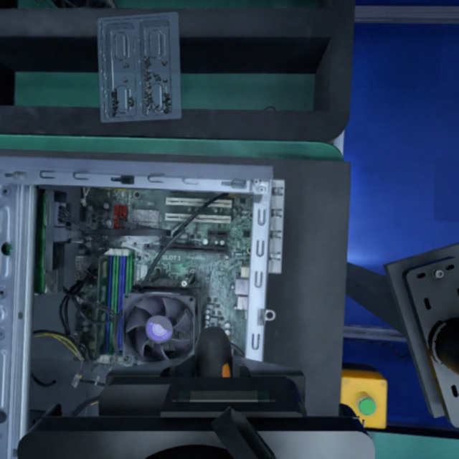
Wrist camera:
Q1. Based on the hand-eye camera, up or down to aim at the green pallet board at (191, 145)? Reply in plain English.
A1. For pointing at the green pallet board at (191, 145), the required shift in the wrist image is up.

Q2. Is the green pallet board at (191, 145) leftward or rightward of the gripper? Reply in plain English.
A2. To reach the green pallet board at (191, 145), the hand has to go left.

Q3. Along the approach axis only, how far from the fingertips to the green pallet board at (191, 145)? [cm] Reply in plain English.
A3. In the gripper's forward direction, the gap from the tips to the green pallet board at (191, 145) measures 24.8 cm.

